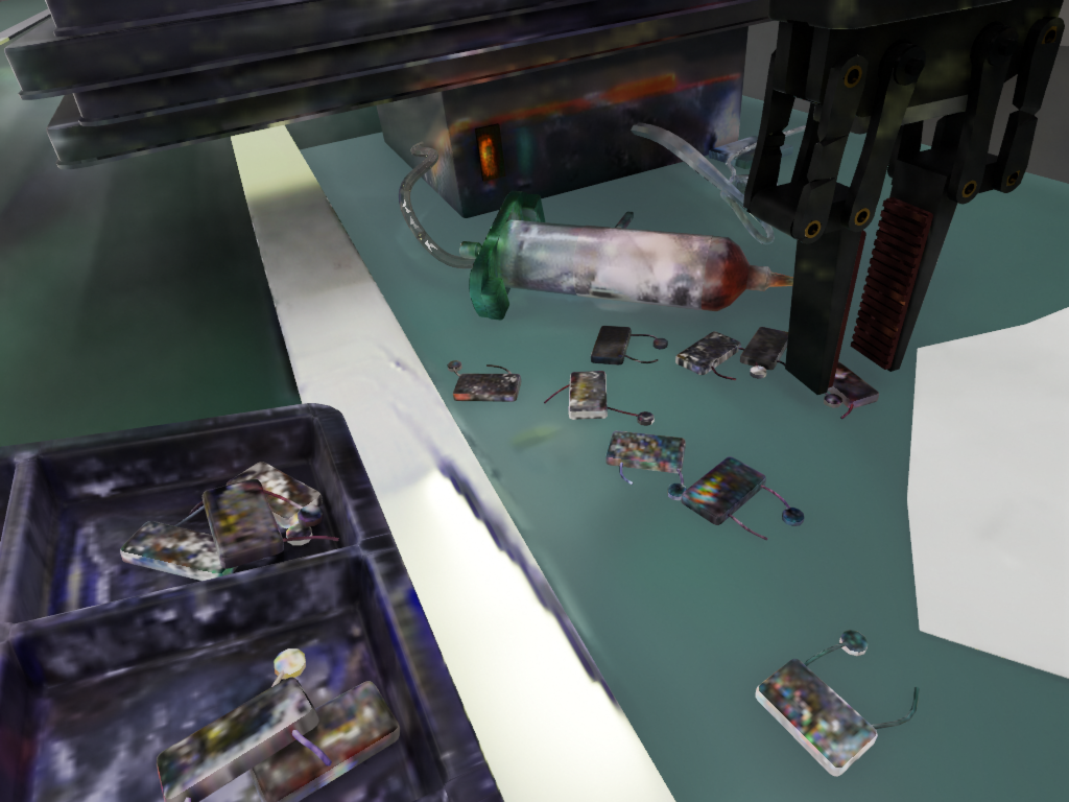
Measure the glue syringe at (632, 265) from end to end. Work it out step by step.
Actual span ≈ 13.5 cm
Endpoints: (497, 253), (747, 276)
Span in pixels = √((747 - 497)² + (276 - 253)²) = 251 px
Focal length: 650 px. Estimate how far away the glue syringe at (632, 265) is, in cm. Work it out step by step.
Depth = focal length × actual span / span in pixels = 650 × 13.5 / 251 = 35.0 cm
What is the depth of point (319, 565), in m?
0.170
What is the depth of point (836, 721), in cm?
17.4
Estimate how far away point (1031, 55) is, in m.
0.207
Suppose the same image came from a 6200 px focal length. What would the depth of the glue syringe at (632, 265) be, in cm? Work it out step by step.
Depth = focal length × actual span / span in pixels = 6200 × 13.5 / 251 = 333.5 cm
